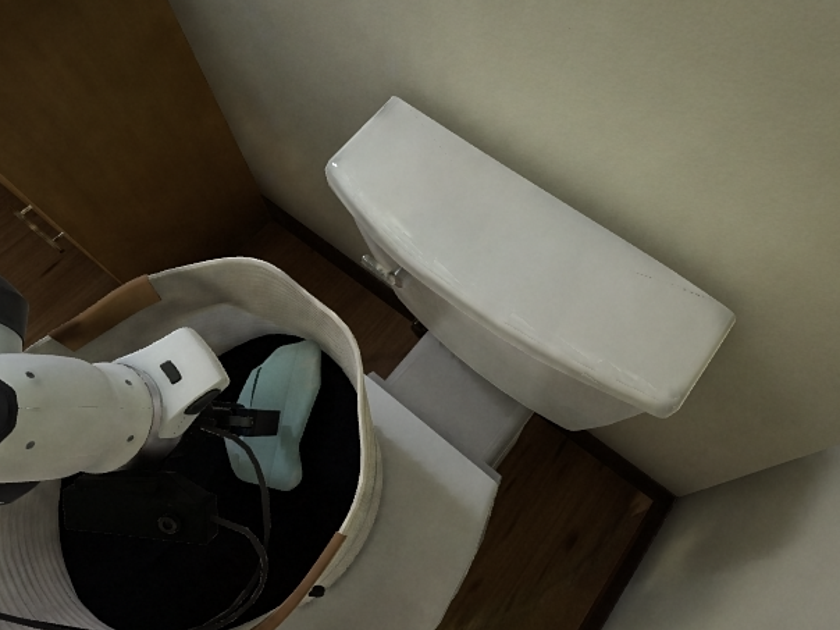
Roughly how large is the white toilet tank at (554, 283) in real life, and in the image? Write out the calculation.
Real size ≈ 47.7 cm
Edge pixels: (340, 149), (700, 375)
Size in pixels = √((700 − 340)² + (375 − 149)²) = 425 px
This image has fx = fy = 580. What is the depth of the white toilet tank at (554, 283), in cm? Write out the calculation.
Distance = focal length × real size / size in pixels = 580 × 47.7 / 425 = 65.1 cm
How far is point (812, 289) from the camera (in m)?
0.56
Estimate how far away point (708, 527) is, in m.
0.94
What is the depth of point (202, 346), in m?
0.50
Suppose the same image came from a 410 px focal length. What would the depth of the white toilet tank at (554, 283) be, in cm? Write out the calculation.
Distance = focal length × real size / size in pixels = 410 × 47.7 / 425 = 46.0 cm
